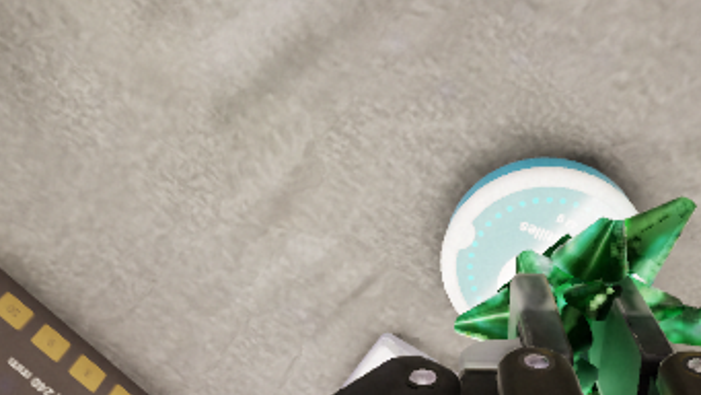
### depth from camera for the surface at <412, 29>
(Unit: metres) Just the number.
0.278

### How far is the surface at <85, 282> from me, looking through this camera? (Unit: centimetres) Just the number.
34.3

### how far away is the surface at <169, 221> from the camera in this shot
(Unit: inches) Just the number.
12.8

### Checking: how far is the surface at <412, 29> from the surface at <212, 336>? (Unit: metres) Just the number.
0.159

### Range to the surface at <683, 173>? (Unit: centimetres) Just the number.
28.3

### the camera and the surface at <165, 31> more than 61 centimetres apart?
no

